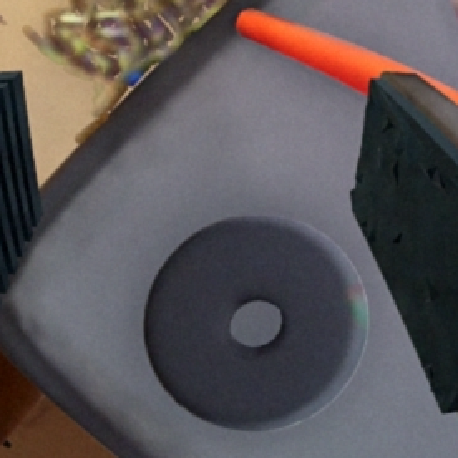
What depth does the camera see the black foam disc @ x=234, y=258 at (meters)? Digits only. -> 0.135
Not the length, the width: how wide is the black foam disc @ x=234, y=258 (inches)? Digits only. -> 2.5
